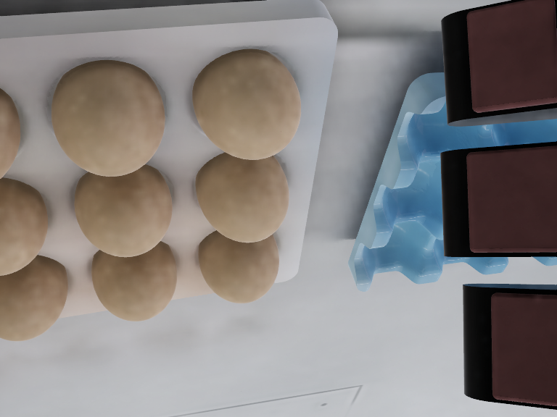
i need the depth for the spot at pixel <446, 68>
I need it in centimeters. Answer: 15.1 centimetres
Based on this photo, what's the distance between the spot at pixel <270, 79> and the spot at pixel <397, 176>, in centimeters? Answer: 9.8 centimetres
Camera-to-spot at pixel <287, 375> range, in centimeters? Answer: 51.4 centimetres
Could you work out the distance between the spot at pixel <446, 68> and the spot at pixel <211, 198>, in centimeters? Answer: 14.0 centimetres
Is the spot at pixel <47, 218> nearer to the camera than the spot at pixel <270, 79>, or the other way round? Answer: The spot at pixel <270, 79>
